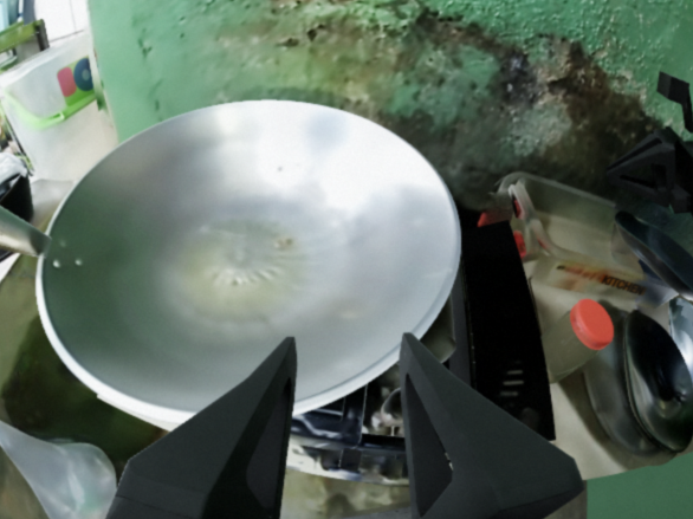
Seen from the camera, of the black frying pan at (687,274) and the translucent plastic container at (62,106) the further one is the translucent plastic container.
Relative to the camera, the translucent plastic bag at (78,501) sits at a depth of 13.8 inches.
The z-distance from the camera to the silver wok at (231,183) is 12.8 inches.
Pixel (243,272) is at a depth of 11.0 inches.
